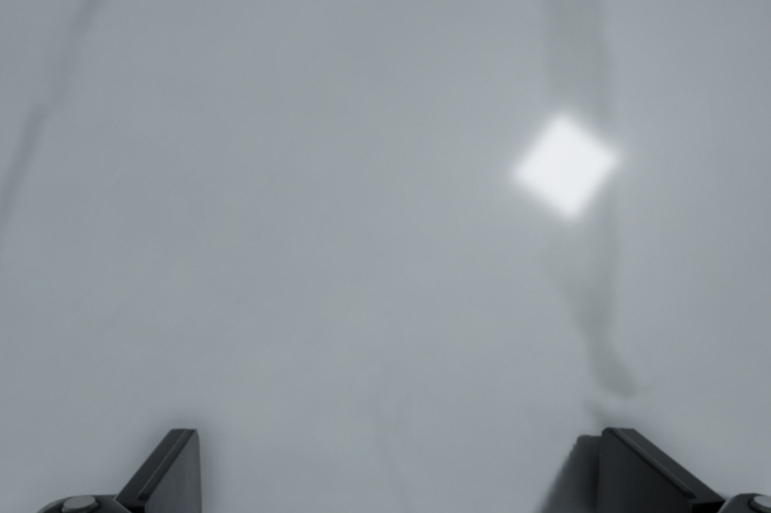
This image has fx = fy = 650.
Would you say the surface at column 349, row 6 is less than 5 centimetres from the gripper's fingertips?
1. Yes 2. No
2.
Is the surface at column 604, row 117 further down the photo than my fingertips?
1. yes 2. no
2.
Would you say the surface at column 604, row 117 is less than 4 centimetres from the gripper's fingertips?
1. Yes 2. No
2.
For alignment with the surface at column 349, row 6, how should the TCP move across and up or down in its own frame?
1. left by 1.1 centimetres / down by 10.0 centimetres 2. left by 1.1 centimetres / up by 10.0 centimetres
2.
